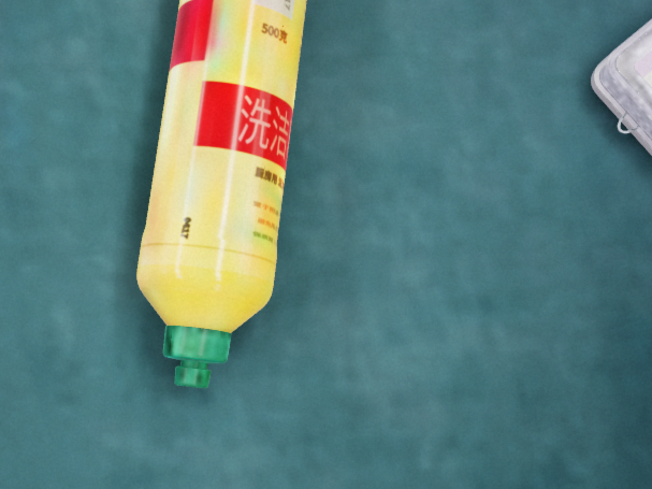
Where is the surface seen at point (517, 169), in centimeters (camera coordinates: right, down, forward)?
(9.6, -3.8, 44.1)

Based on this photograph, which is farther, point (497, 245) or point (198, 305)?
point (497, 245)

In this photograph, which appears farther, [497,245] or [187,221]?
[497,245]

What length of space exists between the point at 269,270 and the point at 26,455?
0.143m

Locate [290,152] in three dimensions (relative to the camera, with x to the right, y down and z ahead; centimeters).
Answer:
(-1.8, -4.6, 43.6)

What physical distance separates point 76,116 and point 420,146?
0.171m

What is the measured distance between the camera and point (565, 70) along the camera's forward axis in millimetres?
452

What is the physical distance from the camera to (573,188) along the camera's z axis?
441mm

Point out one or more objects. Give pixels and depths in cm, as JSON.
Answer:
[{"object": "yellow bottle", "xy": [225, 256], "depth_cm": 36.6}]

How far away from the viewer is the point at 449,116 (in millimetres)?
444

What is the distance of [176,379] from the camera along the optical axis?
0.380 m

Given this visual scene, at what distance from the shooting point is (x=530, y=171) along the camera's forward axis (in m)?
0.441

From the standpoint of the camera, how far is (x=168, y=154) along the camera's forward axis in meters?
0.381

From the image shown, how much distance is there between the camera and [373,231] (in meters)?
0.432

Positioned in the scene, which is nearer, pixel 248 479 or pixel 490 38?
pixel 248 479

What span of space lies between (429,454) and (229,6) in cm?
22.4

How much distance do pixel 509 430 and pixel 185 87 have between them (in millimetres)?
219

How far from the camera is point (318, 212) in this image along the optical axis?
432 millimetres
